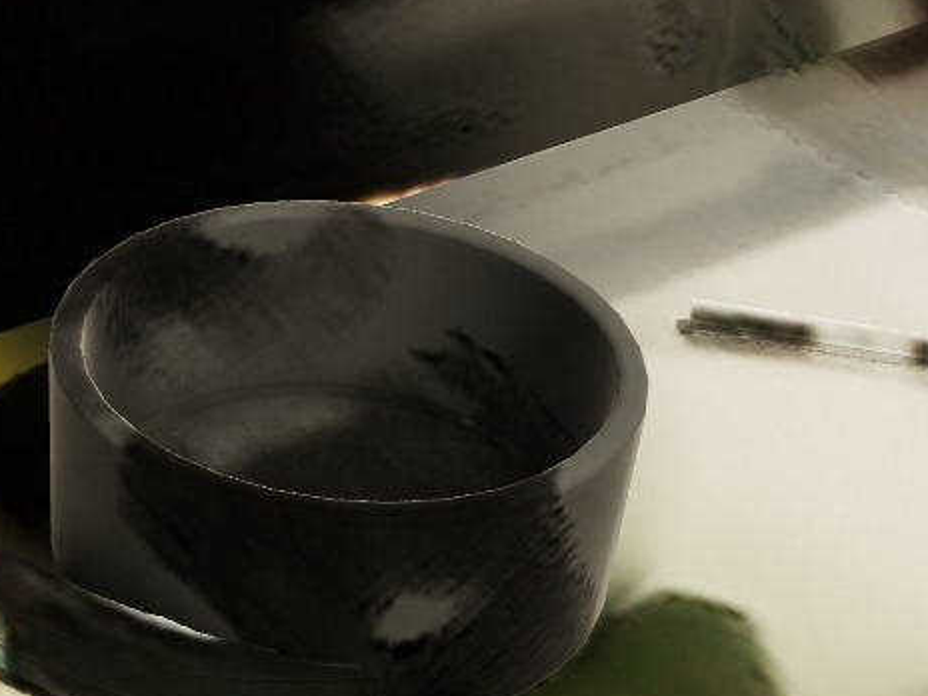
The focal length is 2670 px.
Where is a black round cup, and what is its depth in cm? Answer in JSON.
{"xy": [275, 493], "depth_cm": 22.6}
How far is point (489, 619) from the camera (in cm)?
23.3
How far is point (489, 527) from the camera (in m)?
0.227
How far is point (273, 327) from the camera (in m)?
0.275
